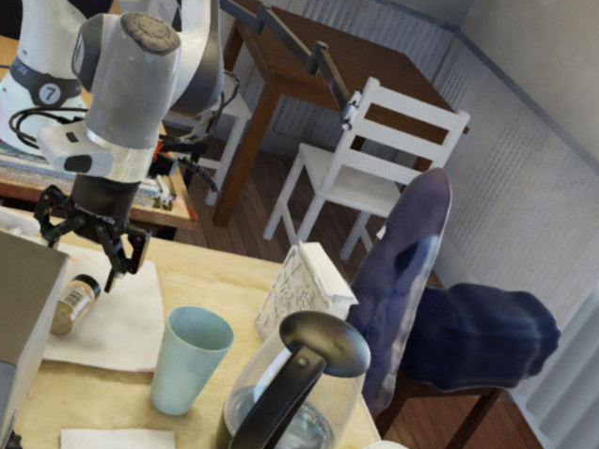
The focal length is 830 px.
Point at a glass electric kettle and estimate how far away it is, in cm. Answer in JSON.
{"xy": [263, 430], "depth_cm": 90.7}
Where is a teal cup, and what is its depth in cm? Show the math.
Position in the image: (197, 335)
Edges: (151, 401), (212, 311)
Size in pixels = √((212 − 151)² + (401 − 311)²) = 109 px
Actual size ≈ 14.1 cm
Depth = focal length × actual size / size in pixels = 830 × 14.1 / 109 = 107.4 cm
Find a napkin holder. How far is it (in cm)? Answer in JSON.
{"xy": [299, 280], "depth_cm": 122.2}
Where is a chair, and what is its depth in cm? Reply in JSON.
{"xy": [479, 330], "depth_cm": 220.3}
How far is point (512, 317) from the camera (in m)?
2.266
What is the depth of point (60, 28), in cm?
134.3
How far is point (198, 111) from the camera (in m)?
1.054
